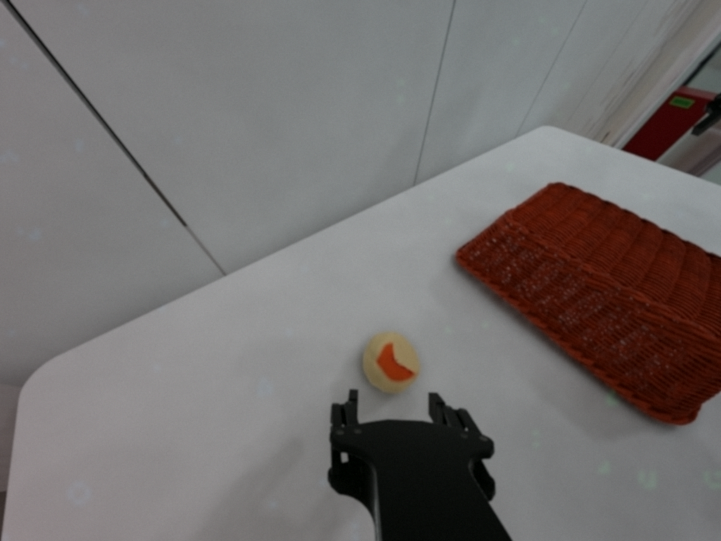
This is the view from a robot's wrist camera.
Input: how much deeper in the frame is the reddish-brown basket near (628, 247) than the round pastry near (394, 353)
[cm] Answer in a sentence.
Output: The camera's distance to the reddish-brown basket near (628, 247) is greater than its distance to the round pastry near (394, 353) by 3.4 centimetres.
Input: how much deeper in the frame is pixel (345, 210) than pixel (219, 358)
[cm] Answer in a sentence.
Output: The camera's distance to pixel (345, 210) is greater than its distance to pixel (219, 358) by 13.6 centimetres.
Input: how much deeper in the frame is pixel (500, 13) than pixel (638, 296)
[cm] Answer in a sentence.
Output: The camera's distance to pixel (500, 13) is greater than its distance to pixel (638, 296) by 11.5 centimetres.
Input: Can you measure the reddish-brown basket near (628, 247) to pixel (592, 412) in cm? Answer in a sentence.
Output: The reddish-brown basket near (628, 247) and pixel (592, 412) sit about 18.4 centimetres from each other.
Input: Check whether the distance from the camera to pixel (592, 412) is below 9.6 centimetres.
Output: No.
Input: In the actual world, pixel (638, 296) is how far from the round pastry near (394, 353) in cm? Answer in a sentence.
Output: The straight-line distance between pixel (638, 296) and the round pastry near (394, 353) is 23.6 centimetres.
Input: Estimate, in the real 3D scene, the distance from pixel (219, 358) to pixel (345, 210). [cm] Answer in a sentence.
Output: The distance separating pixel (219, 358) and pixel (345, 210) is roughly 28.6 centimetres.
